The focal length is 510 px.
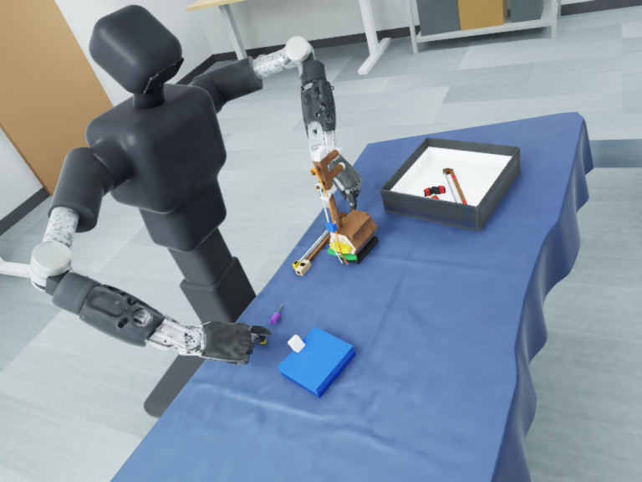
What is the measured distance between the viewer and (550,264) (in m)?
1.141

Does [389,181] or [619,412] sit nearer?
[389,181]

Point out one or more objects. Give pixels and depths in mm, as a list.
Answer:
- bow [306, 264]: 1209 mm
- erhu [359, 232]: 1155 mm
- box [491, 179]: 1293 mm

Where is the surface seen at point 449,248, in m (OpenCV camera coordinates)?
(0.289, 0.016, 1.144)

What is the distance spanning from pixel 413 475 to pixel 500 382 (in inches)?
8.56

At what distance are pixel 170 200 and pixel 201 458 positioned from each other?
0.575 m

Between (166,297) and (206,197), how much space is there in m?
1.289

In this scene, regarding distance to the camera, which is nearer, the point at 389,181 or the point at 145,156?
the point at 145,156

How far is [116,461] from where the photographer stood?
1.810m

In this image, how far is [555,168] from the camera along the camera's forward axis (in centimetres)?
126.3

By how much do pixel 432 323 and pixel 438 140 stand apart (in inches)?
23.38

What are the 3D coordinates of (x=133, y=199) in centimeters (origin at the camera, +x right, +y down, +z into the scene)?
(-44.4, -9.8, 120.0)

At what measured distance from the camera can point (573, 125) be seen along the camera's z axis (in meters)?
1.385

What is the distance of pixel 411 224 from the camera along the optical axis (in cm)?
124.5

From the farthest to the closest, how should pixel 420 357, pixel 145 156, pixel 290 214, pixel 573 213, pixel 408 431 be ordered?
1. pixel 290 214
2. pixel 573 213
3. pixel 145 156
4. pixel 420 357
5. pixel 408 431

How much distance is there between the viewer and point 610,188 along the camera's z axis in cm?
221.6

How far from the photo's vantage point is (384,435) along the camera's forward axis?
84.0cm

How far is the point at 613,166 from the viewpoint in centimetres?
232.3
